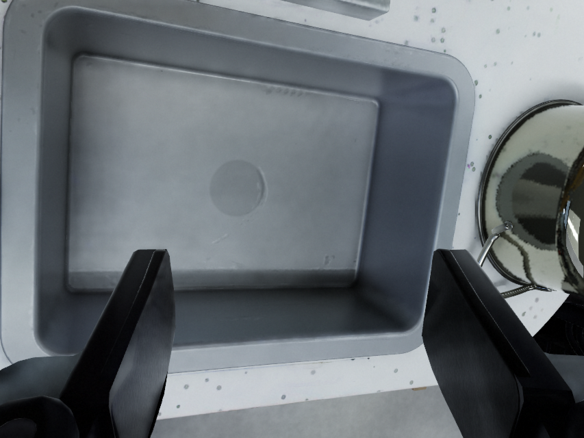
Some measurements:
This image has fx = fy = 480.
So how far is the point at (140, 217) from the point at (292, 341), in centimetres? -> 12.1 cm
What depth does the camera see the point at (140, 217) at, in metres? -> 0.294 m
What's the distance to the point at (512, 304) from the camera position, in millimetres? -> 346 mm
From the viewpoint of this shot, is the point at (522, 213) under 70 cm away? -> Yes
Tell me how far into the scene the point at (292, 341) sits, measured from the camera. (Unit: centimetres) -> 27.5 cm
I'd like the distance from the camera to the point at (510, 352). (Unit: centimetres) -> 6.5 cm
